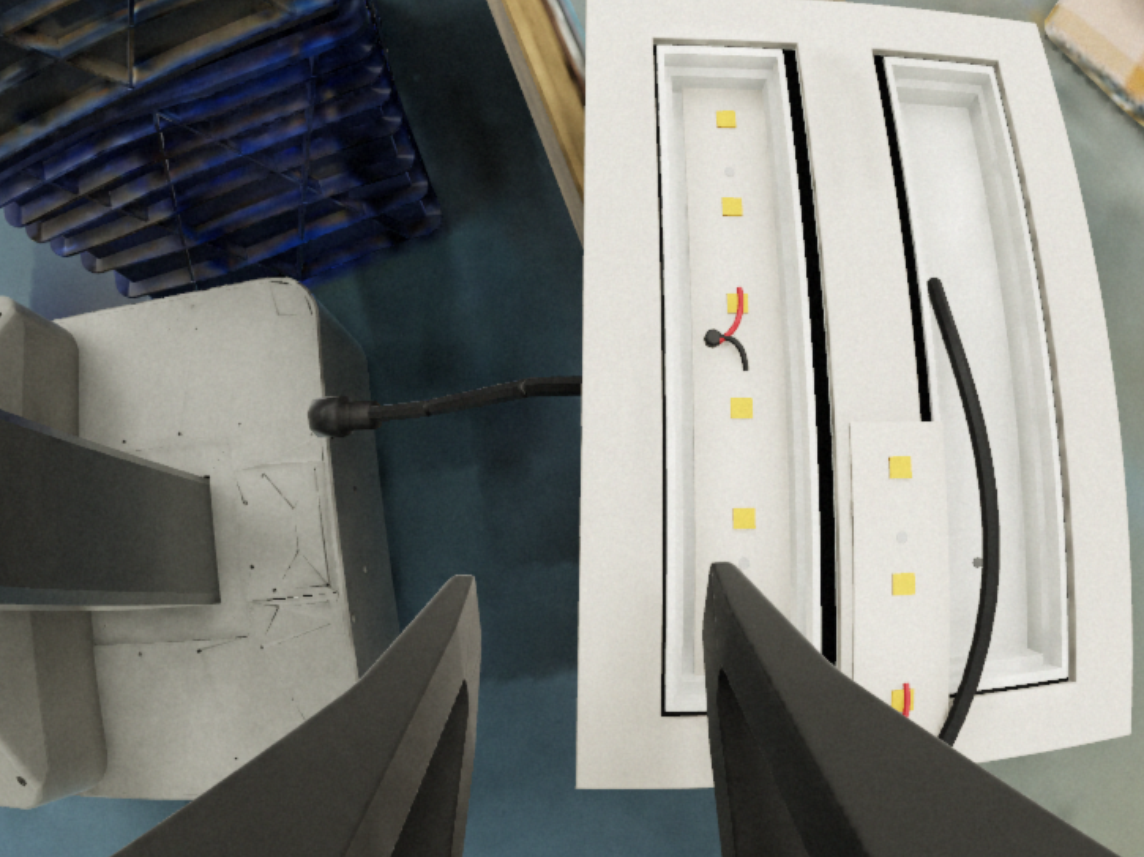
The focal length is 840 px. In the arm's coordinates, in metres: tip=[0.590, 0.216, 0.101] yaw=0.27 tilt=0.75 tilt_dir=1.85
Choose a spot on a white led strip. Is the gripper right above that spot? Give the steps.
White led strip: pixel (890, 581)
Going straight down, the gripper lands at: (590, 601)
Gap right in the image ≈ 0.050 m
Gap up in the image ≈ 0.001 m
Image right, in the arm's axes = (cos(yaw), sin(yaw)) = (cos(0.27), sin(0.27)) = (0.964, 0.267)
Image up, in the arm's axes = (-sin(yaw), cos(yaw)) = (-0.267, 0.964)
Move = gap right × image right + gap up × image up = 0.050 × (0.964, 0.267) + 0.001 × (-0.267, 0.964) = (0.048, 0.014) m
New position = tip + move = (0.590, 0.216) + (0.048, 0.014) = (0.638, 0.230) m
Length of the move = √(0.048² + 0.014²) = 0.050 m
Lined up (within 0.02 m)? 0.050 ≥ 0.02, so no
